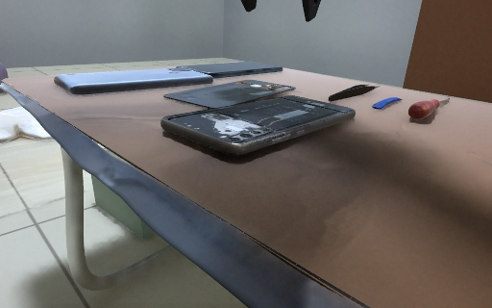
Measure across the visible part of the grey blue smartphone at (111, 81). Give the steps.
True size ≈ 16.5 cm
Opposite edges: (57, 85), (211, 76)
Apparent size = √((211 − 57)² + (85 − 76)²) = 154 px
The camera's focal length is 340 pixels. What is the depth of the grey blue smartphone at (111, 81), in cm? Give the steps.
Depth = focal length × true size ÷ apparent size = 340 × 16.5 ÷ 154 = 36.4 cm
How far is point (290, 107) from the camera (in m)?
0.292
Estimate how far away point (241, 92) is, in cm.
36.5
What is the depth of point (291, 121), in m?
0.250
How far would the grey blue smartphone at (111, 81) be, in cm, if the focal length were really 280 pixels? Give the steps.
Depth = focal length × true size ÷ apparent size = 280 × 16.5 ÷ 154 = 30.0 cm
